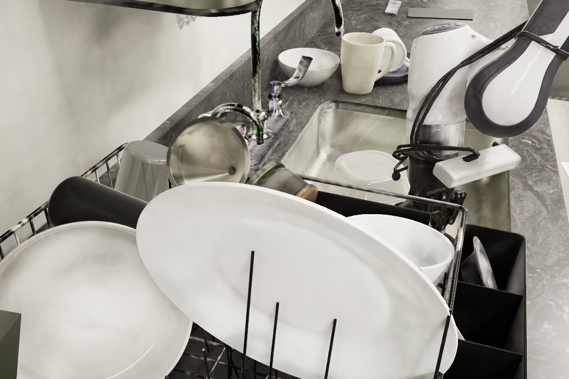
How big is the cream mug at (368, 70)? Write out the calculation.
True span ≈ 13.1 cm
Edge pixels: (368, 32), (368, 93)
Span in pixels = 93 - 32 = 61 px
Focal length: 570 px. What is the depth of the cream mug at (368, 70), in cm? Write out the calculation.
Depth = focal length × true span / span in pixels = 570 × 13.1 / 61 = 122.4 cm
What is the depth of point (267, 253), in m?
0.398
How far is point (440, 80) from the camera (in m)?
0.795
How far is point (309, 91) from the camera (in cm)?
127.3
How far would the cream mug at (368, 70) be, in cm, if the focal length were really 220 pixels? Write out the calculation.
Depth = focal length × true span / span in pixels = 220 × 13.1 / 61 = 47.2 cm
